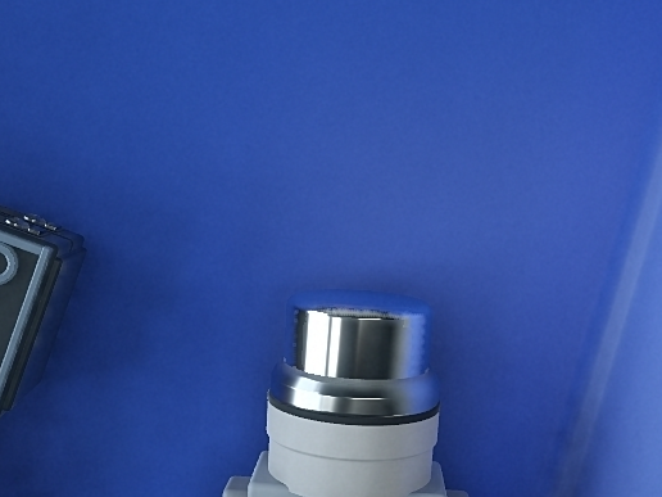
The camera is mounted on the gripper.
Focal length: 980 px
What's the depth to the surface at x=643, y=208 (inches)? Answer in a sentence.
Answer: In camera coordinates, the surface at x=643, y=208 has a depth of 7.2 in.
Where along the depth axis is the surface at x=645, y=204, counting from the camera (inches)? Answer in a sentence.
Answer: The surface at x=645, y=204 is at a depth of 7.2 in.
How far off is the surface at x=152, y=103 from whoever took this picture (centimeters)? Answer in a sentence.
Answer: The estimated depth of the surface at x=152, y=103 from the camera is 18.7 cm.
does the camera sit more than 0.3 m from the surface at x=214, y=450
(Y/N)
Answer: N
